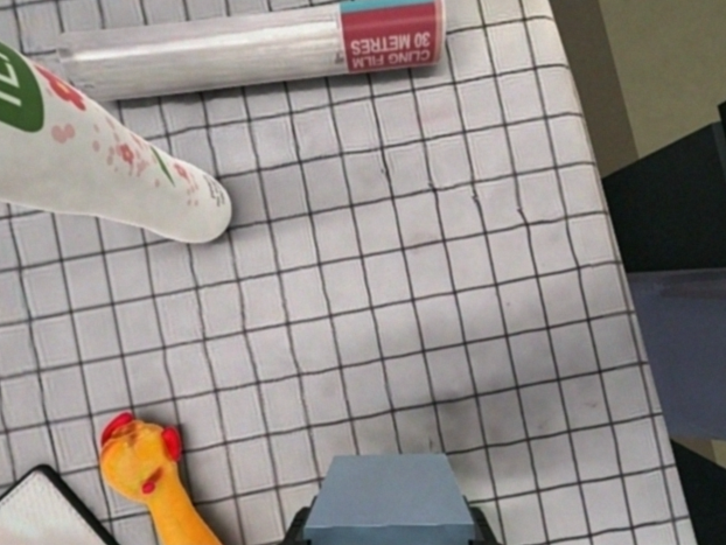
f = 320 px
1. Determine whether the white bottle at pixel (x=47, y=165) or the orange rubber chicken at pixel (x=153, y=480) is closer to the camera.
white bottle
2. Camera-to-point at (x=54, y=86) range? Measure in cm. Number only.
14.9
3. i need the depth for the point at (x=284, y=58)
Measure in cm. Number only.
27.1
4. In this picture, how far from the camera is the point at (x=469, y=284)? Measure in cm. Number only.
28.7
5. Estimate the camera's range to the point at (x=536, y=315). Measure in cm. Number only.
27.8
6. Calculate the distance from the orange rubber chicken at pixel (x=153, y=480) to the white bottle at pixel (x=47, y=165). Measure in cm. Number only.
25.1
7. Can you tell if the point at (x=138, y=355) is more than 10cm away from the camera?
yes
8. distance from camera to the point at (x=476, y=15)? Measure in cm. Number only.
29.7
